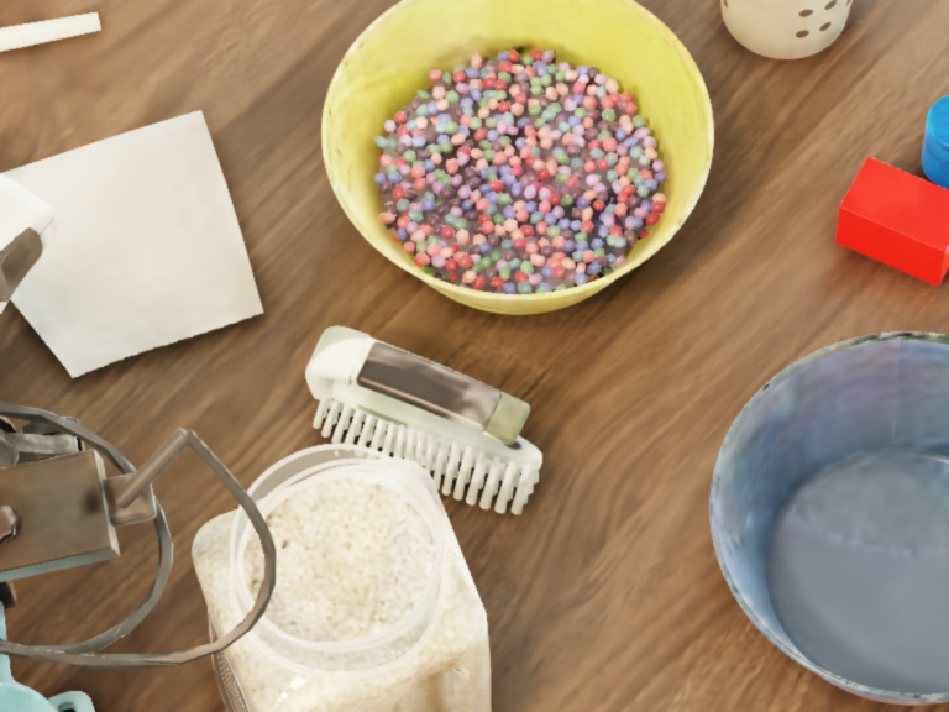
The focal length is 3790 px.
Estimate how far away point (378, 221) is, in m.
1.71
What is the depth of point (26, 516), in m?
1.40
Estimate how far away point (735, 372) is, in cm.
170.1
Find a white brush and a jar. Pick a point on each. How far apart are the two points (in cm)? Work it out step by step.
White brush: pixel (433, 420), depth ≈ 165.1 cm
Jar: pixel (396, 637), depth ≈ 148.3 cm
Difference across the image ≈ 8.3 cm
Depth difference = 165.1 - 148.3 = 16.8 cm
Total distance = sqrt(difference across the image^2 + depth difference^2) = sqrt(8.3^2 + 16.8^2) = 18.7 cm
